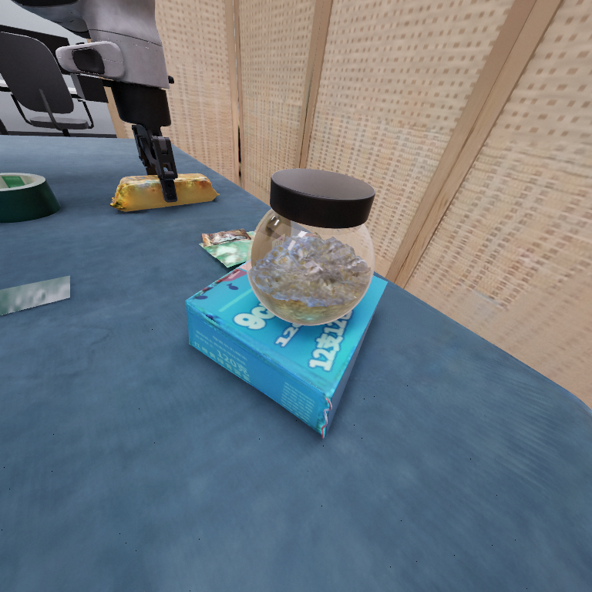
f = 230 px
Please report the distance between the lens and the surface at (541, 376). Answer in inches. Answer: ~9.2 in
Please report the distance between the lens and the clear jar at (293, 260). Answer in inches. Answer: ~5.3 in
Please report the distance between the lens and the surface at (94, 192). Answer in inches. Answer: ~18.3 in
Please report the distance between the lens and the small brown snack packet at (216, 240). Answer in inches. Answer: ~14.1 in
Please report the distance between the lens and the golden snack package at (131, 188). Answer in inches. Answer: ~15.4 in
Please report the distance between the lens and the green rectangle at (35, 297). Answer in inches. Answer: ~9.3 in
